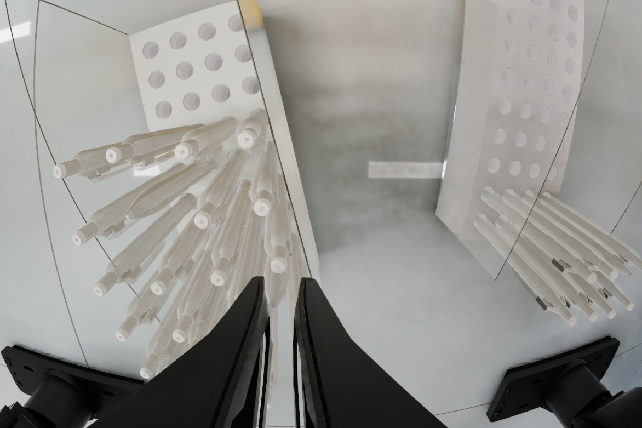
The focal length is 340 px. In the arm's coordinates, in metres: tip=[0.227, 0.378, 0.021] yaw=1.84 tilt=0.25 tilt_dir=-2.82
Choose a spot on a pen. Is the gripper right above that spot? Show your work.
Pen: at (549, 298)
Going straight down, the gripper lands at: (281, 287)
Error right in the picture: about 0.117 m
Error up in the picture: about -0.020 m
Picture right, in the arm's axes = (cos(yaw), sin(yaw)) = (cos(1.84), sin(1.84)) = (-0.266, 0.964)
Picture up, in the arm's axes = (-sin(yaw), cos(yaw)) = (-0.964, -0.266)
Move = error right * picture right + error up * picture up = 0.117 * (-0.266, 0.964) + (-0.020) * (-0.964, -0.266) = (-0.012, 0.118) m
Goal = tip + move = (0.227, 0.378) + (-0.012, 0.118) = (0.215, 0.496) m
Length of the move = sqrt((-0.012)^2 + 0.118^2) = 0.119 m
Lined up (within 0.02 m)? 0.119 >= 0.02, so no
